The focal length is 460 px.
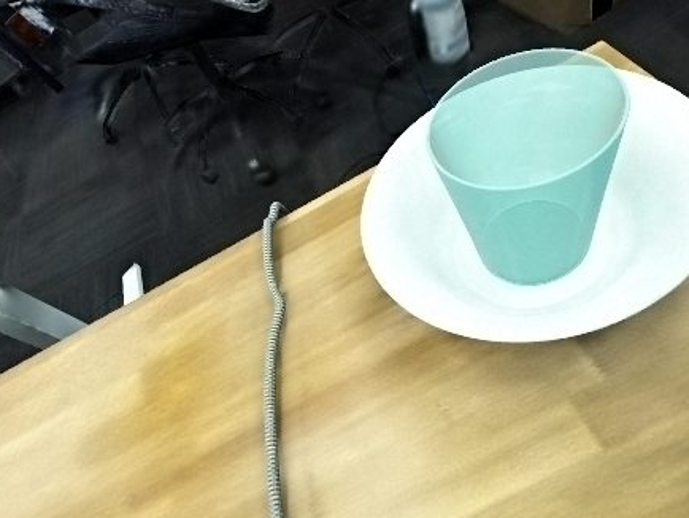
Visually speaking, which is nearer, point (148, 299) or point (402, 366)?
point (402, 366)

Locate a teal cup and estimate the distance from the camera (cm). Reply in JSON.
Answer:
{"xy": [548, 105], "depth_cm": 21.7}

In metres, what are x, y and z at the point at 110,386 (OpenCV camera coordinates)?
(-0.156, 0.088, 0.318)

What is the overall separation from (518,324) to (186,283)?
24.9 centimetres

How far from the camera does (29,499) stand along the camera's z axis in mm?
289

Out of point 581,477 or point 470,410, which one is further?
point 470,410

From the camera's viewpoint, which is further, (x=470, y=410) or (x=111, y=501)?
(x=111, y=501)

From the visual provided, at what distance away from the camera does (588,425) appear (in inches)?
7.34

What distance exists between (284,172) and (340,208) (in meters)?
1.327

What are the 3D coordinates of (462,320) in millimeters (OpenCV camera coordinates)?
(50, 26, 188)

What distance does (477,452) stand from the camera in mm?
198

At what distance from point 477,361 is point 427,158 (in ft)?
0.377

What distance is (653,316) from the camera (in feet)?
0.664

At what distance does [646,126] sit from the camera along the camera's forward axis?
21.6 centimetres

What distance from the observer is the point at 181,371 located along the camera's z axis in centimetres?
30.0

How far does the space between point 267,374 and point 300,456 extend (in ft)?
0.172

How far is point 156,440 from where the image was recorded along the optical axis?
0.905 feet

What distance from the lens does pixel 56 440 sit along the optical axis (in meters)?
0.309
